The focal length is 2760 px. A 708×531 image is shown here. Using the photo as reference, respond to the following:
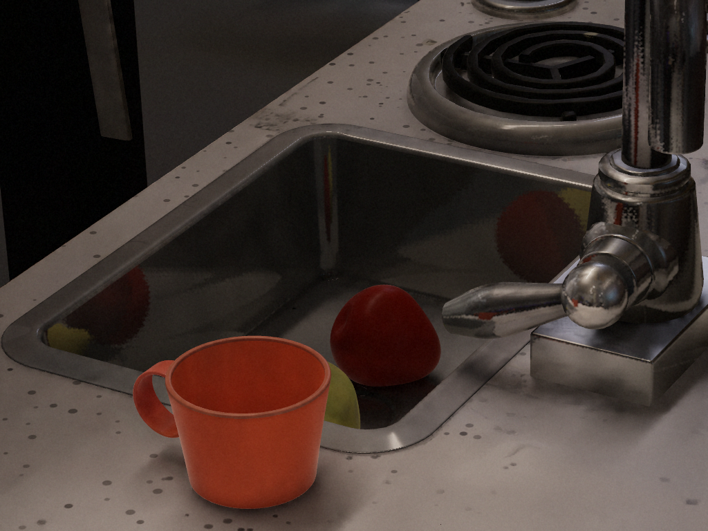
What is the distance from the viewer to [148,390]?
0.994m

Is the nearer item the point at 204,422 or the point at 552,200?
the point at 204,422

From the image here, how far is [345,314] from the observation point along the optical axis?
1.163 m

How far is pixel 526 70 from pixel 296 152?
122mm

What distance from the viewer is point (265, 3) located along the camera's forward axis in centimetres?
292.5

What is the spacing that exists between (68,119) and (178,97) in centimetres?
124.3

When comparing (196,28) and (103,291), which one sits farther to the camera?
(196,28)

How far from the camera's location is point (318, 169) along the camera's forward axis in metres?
1.246

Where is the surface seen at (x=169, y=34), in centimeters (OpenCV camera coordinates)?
(-19.1, -23.9, 285.3)

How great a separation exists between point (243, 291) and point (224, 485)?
0.258 meters

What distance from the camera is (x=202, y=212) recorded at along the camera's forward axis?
117.2cm

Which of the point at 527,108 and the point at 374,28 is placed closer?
the point at 527,108

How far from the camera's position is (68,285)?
1.116 m

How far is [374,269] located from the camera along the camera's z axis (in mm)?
1252

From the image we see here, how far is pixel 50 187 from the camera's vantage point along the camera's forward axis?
148.4 cm

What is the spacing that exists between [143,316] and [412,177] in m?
0.155

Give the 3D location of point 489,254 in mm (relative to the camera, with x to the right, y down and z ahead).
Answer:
(60, -5, 1220)
